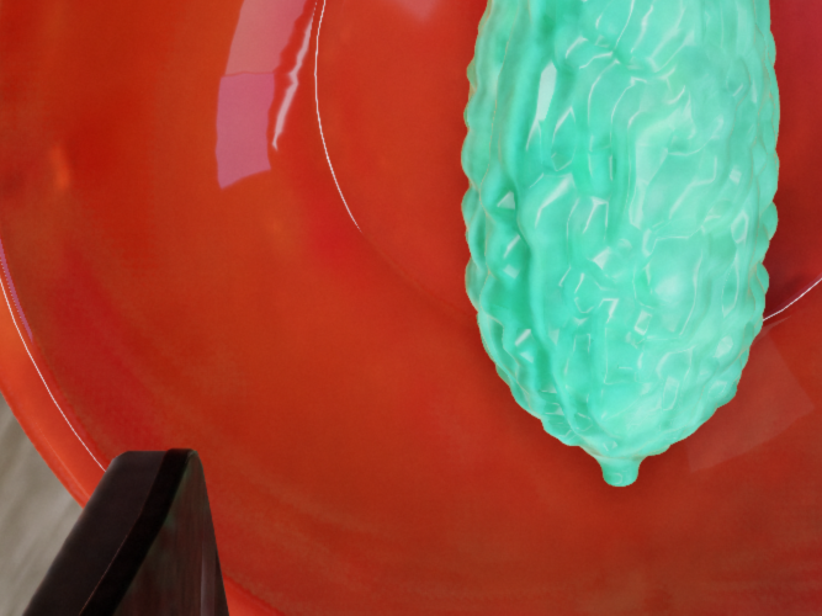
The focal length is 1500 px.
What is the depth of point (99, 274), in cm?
19.4
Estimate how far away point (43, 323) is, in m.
0.185
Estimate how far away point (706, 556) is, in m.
0.223
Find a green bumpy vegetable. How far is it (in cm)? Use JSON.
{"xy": [597, 57], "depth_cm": 17.8}
